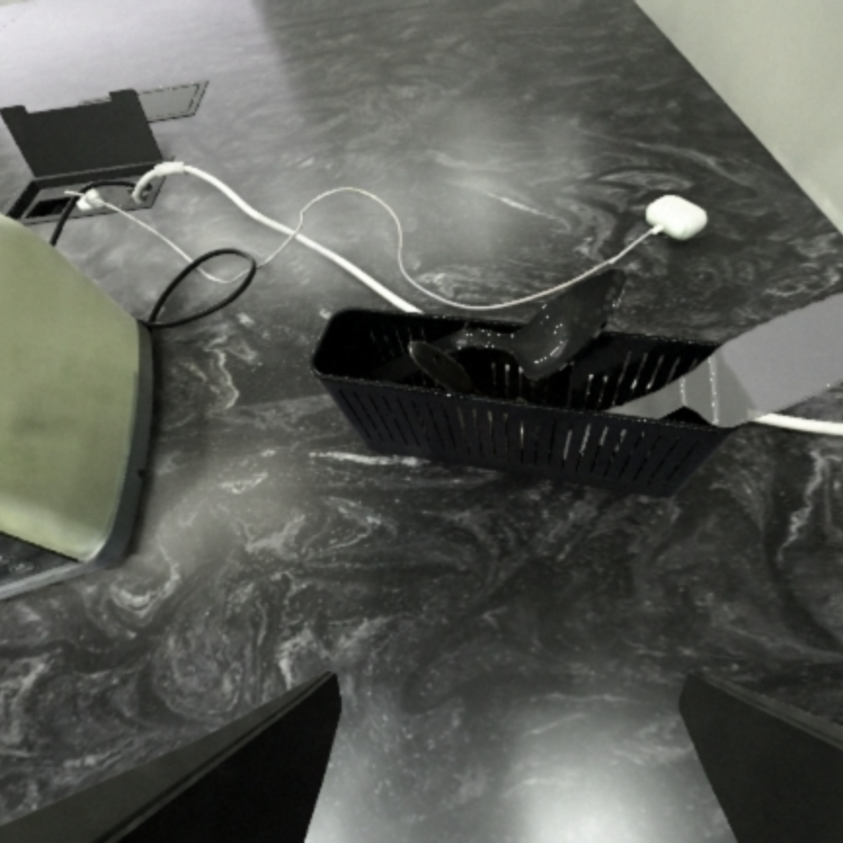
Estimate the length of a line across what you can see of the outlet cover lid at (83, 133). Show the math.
Actual size: about 19.7 cm
Edge pixels: (16, 143), (148, 124)
Apparent size = sqrt((148 - 16)^2 + (143 - 124)^2) = 133 px
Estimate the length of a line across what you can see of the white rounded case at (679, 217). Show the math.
Actual size: about 6.2 cm
Edge pixels: (646, 210), (705, 224)
Apparent size = sqrt((705 - 646)^2 + (224 - 210)^2) = 61 px
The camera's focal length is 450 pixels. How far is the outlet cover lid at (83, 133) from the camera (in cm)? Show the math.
Distance = focal length * actual size / apparent size = 450 * 19.7 / 133 = 66.7 cm
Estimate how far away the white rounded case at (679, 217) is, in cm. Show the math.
Distance = focal length * actual size / apparent size = 450 * 6.2 / 61 = 45.7 cm
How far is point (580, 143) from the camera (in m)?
0.594
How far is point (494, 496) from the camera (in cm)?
34.6
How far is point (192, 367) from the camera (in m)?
0.444
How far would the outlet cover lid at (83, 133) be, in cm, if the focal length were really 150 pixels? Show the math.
Distance = focal length * actual size / apparent size = 150 * 19.7 / 133 = 22.2 cm
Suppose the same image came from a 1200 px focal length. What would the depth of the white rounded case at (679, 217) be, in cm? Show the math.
Distance = focal length * actual size / apparent size = 1200 * 6.2 / 61 = 122.0 cm
